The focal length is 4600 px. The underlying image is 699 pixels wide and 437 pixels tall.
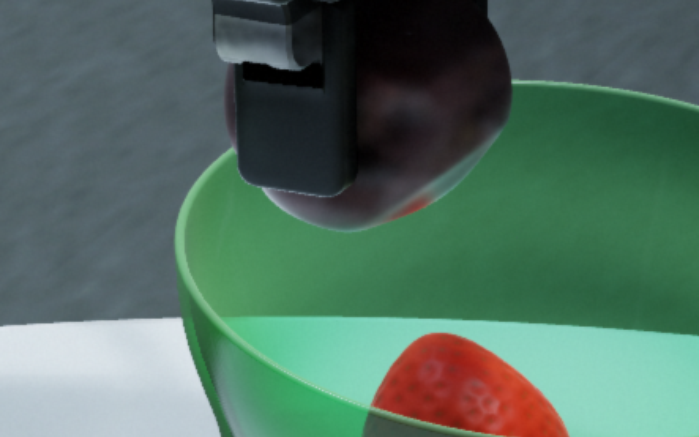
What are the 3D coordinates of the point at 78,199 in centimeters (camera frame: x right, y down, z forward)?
(-15.8, -1.1, 266.9)

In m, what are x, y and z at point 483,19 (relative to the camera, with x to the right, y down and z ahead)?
(0.025, -0.037, 0.860)

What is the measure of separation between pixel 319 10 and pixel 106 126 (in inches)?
75.87

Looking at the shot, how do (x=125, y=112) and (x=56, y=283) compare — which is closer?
(x=56, y=283)

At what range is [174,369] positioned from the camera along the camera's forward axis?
1046 millimetres

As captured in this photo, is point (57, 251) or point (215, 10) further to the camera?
point (57, 251)

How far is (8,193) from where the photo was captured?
2671mm

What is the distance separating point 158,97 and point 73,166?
0.345 ft

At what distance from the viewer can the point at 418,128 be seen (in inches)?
33.31

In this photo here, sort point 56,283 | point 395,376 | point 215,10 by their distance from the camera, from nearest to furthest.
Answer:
point 215,10
point 395,376
point 56,283

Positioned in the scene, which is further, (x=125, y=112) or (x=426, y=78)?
(x=125, y=112)

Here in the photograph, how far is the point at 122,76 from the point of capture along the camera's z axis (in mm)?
2810

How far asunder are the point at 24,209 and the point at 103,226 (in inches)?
1.94

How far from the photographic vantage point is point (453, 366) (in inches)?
37.68

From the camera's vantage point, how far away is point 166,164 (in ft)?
8.90

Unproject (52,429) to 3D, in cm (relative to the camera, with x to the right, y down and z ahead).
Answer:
(-6.6, 4.7, 102.0)

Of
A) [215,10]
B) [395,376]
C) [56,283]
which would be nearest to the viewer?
[215,10]

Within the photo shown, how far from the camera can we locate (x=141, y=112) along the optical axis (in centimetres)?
276.9

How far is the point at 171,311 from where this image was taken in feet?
8.40

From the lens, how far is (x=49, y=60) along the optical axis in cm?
282.4

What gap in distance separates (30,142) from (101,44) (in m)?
0.14

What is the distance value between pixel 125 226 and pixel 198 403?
161.3cm

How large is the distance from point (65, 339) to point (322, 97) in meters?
0.23
